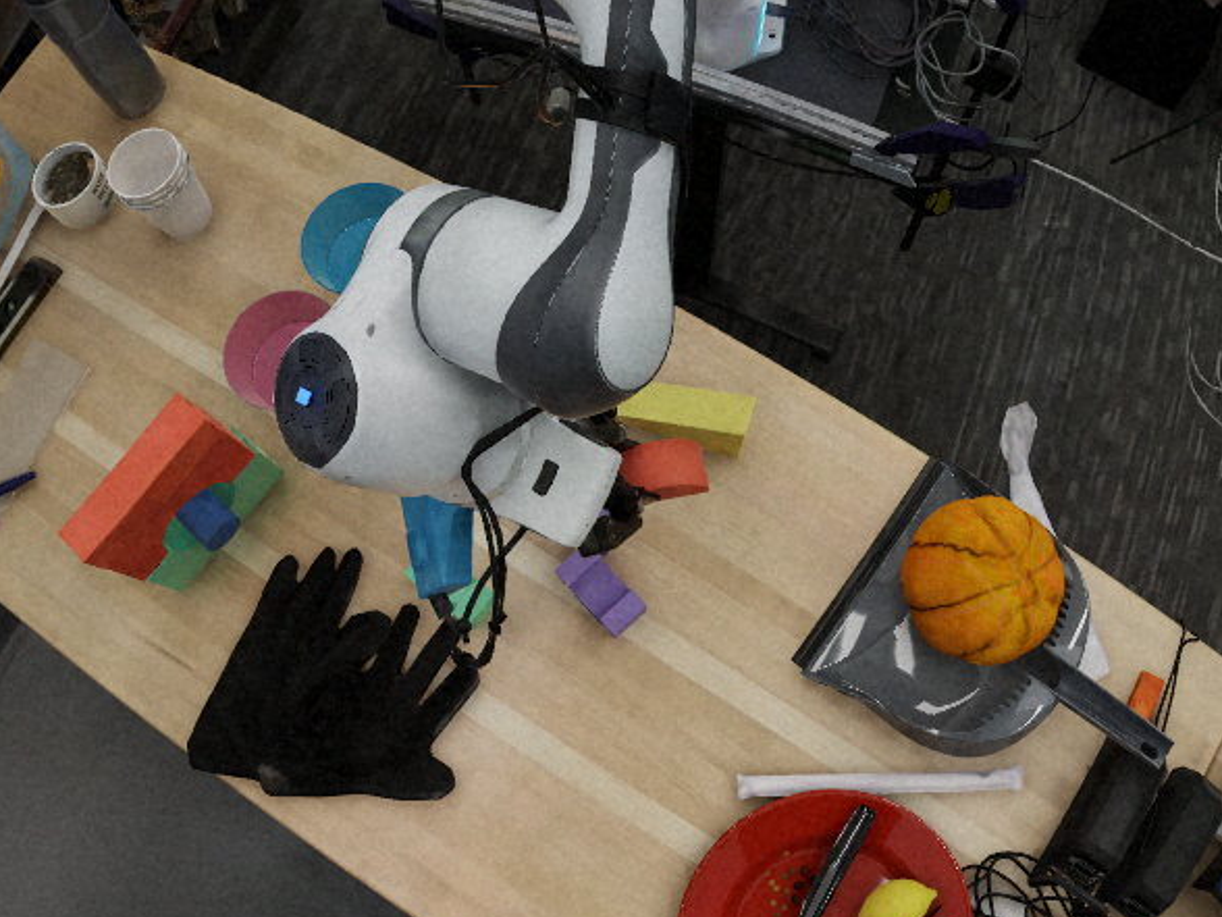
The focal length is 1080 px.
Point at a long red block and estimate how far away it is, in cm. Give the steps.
Position in the image: (111, 518)
Edges: (77, 557), (201, 410)
Span in pixels = √((201 − 77)² + (557 − 410)²) = 192 px
Physical span ≈ 15.2 cm
Depth = focal length × physical span ÷ span in pixels = 1080 × 15.2 ÷ 192 = 85.5 cm
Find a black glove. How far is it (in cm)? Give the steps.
Position in the image: (291, 637)
Edges: (241, 777), (357, 549)
Span in pixels = √((357 − 241)² + (777 − 549)²) = 256 px
Physical span ≈ 23.2 cm
Depth = focal length × physical span ÷ span in pixels = 1080 × 23.2 ÷ 256 = 97.9 cm
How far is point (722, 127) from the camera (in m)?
1.34
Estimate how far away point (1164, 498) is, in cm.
178.6
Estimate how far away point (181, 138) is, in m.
1.08
